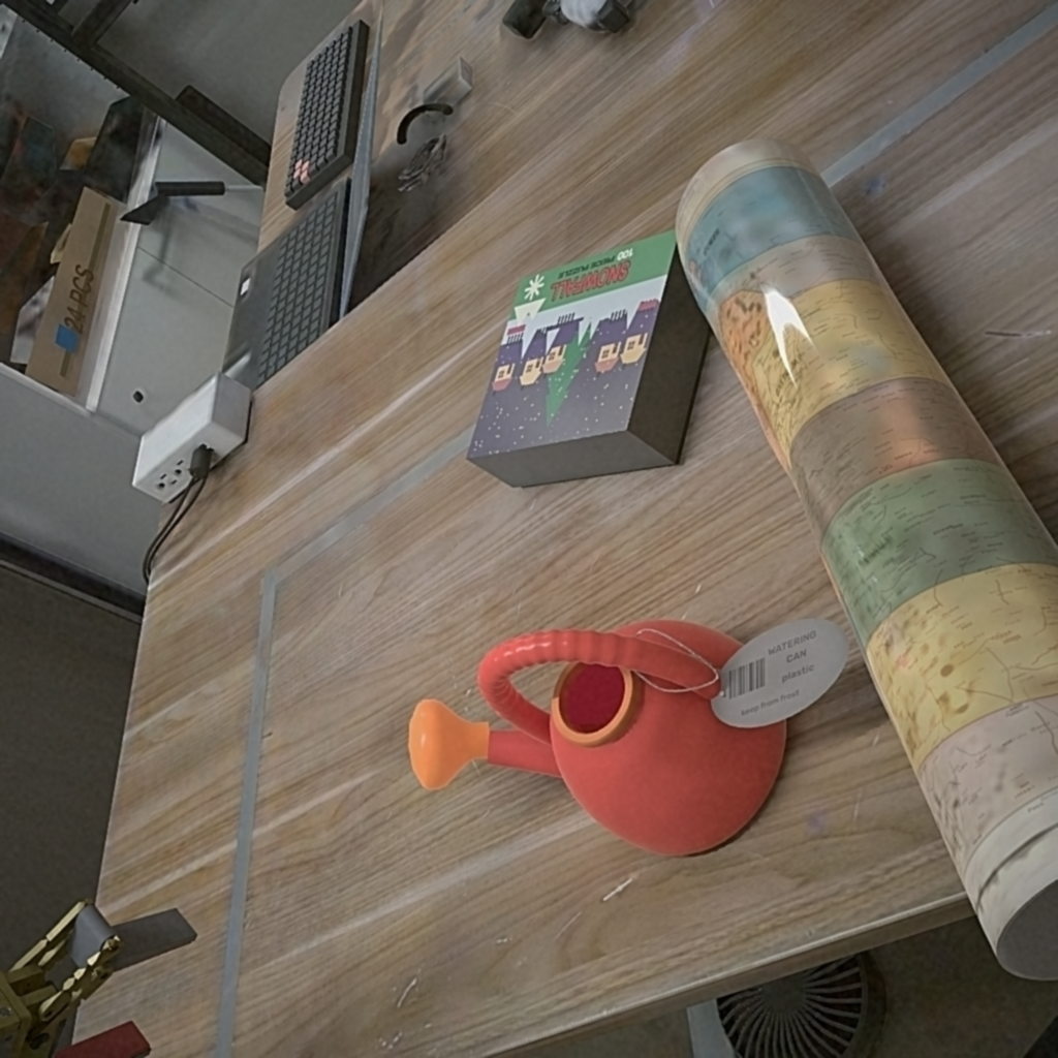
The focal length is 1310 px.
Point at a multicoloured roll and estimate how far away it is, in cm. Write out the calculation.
Location: (960, 668)
Edge pixels: (834, 589), (1028, 501)
Size in the image = √((1028 - 834)² + (589 - 501)²) = 213 px
Real size ≈ 9.1 cm
Depth = focal length × real size / size in the image = 1310 × 9.1 / 213 = 56.0 cm
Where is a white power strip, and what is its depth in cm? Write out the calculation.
Location: (198, 424)
Edge pixels: (138, 488), (250, 390)
Size in the image = √((250 - 138)² + (488 - 390)²) = 149 px
Real size ≈ 15.6 cm
Depth = focal length × real size / size in the image = 1310 × 15.6 / 149 = 137.2 cm
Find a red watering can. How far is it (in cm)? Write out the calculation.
Location: (708, 701)
Edge pixels: (409, 740), (786, 736)
Size in the image = √((786 - 409)² + (740 - 736)²) = 377 px
Real size ≈ 20.5 cm
Depth = focal length × real size / size in the image = 1310 × 20.5 / 377 = 71.2 cm
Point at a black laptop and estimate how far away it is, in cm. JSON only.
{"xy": [281, 289], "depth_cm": 150.5}
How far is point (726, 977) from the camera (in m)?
0.647
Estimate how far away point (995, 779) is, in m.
0.481
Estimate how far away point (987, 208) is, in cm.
73.8
